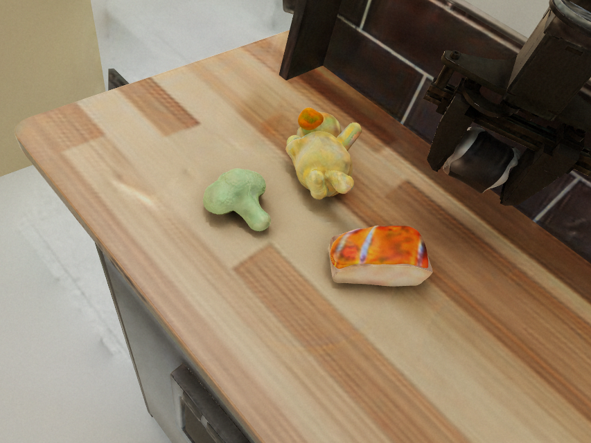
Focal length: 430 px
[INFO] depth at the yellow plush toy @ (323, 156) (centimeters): 26.6
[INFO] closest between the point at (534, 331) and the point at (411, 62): point at (534, 331)
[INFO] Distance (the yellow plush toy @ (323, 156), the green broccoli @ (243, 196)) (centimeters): 5.8
